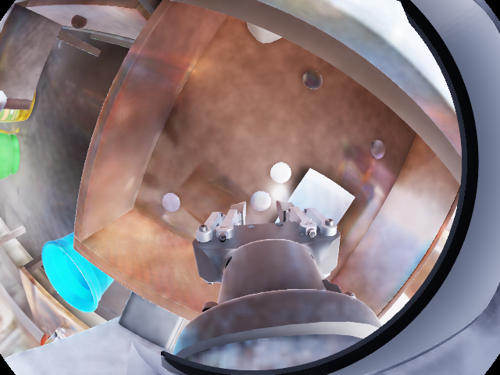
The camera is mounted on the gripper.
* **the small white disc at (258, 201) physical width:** 24 mm
